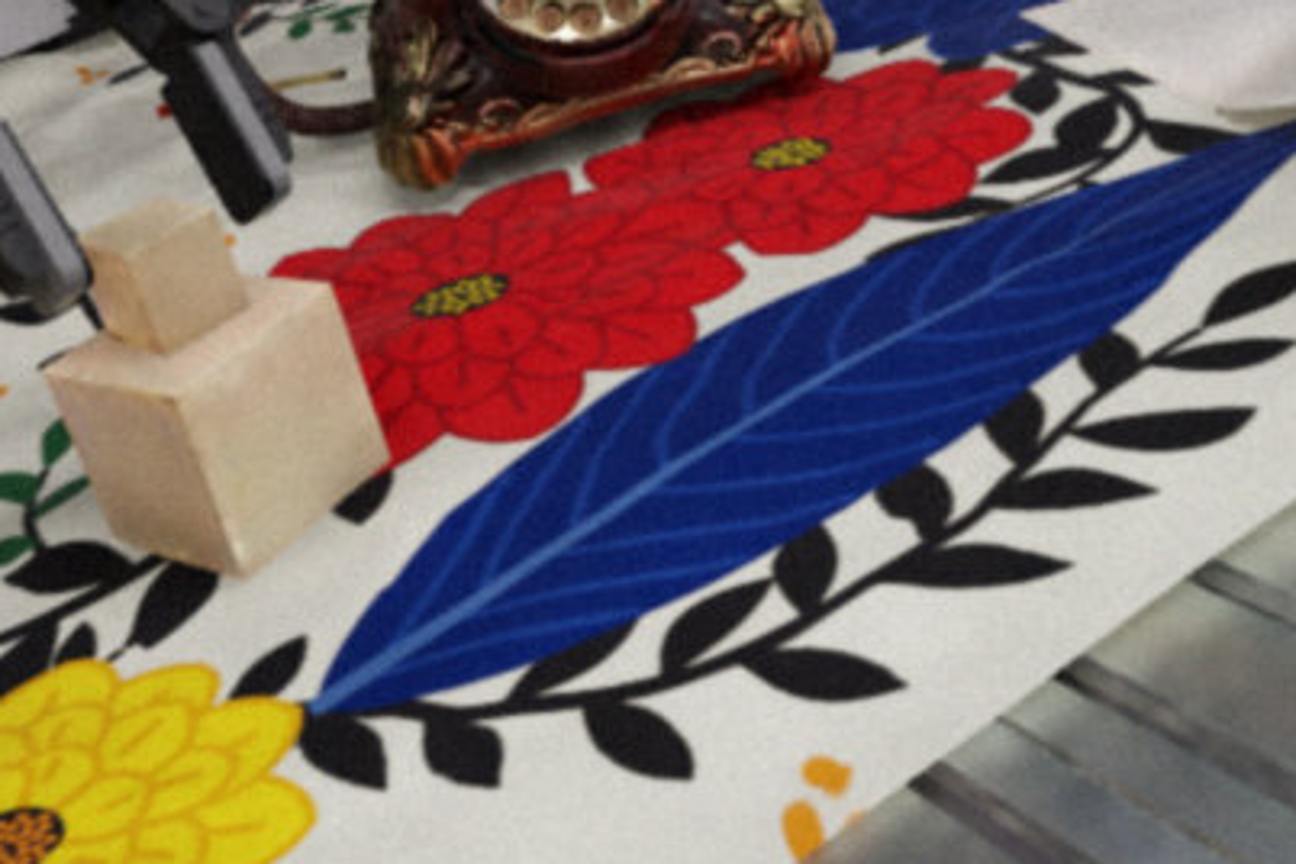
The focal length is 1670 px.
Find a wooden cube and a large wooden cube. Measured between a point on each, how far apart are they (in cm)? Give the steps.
Wooden cube: pixel (166, 294), depth ≈ 43.7 cm
Large wooden cube: pixel (269, 427), depth ≈ 44.3 cm
Difference in the image plane ≈ 4.4 cm
Depth difference = 44.3 - 43.7 = 0.6 cm
Total distance = sqrt(difference in the image plane^2 + depth difference^2) = sqrt(4.4^2 + 0.6^2) = 4.4 cm
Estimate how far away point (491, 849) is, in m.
0.328
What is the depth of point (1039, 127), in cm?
55.7
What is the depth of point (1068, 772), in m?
0.308
